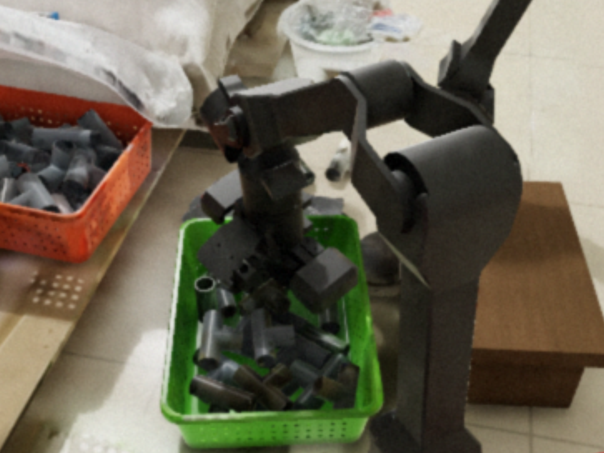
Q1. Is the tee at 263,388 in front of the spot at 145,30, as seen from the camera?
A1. yes

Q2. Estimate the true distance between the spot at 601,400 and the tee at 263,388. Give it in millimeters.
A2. 353

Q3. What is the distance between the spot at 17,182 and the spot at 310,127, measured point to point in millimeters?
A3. 450

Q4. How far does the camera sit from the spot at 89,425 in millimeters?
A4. 783

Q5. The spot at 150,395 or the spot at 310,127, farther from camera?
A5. spot at 150,395

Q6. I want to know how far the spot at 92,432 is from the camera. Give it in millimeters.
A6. 778

